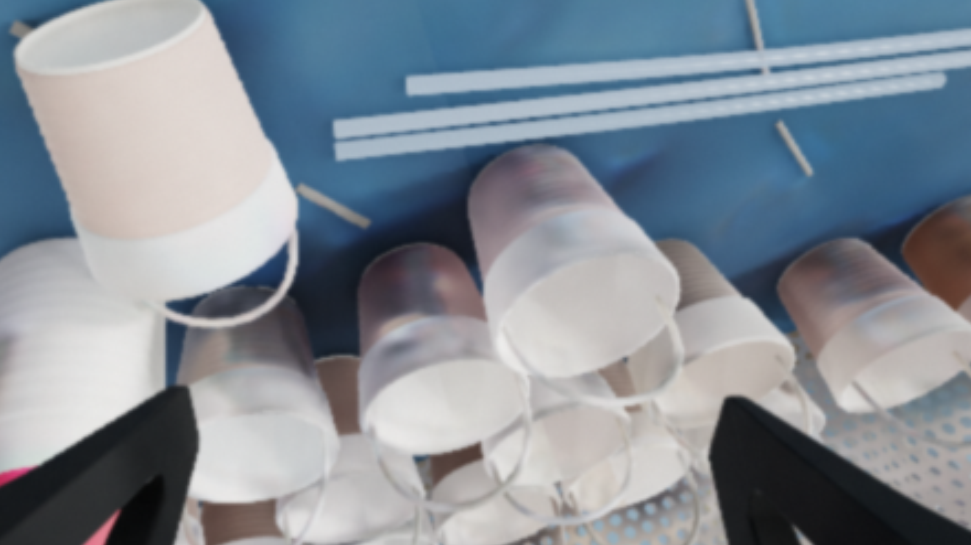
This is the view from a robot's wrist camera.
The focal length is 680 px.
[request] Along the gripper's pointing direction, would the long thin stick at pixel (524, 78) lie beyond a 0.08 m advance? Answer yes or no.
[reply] yes
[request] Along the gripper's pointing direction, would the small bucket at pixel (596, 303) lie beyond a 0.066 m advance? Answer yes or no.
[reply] yes
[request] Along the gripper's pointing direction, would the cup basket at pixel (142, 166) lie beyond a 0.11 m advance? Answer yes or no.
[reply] no
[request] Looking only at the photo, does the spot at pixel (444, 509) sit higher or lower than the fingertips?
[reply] lower
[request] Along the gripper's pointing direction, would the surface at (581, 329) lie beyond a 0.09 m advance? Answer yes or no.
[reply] yes
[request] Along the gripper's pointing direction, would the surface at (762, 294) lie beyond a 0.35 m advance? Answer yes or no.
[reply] no
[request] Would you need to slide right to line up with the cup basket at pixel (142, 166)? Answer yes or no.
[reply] no
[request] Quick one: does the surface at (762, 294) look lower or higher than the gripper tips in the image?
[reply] higher
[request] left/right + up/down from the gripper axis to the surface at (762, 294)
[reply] right: 0.193 m and down: 0.148 m
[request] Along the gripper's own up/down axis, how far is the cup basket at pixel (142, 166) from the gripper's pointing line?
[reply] up: 0.007 m
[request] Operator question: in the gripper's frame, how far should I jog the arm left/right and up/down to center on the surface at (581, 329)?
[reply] right: 0.059 m and down: 0.095 m
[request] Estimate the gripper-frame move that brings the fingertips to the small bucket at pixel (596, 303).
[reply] right: 0.066 m, down: 0.087 m and forward: 0.164 m
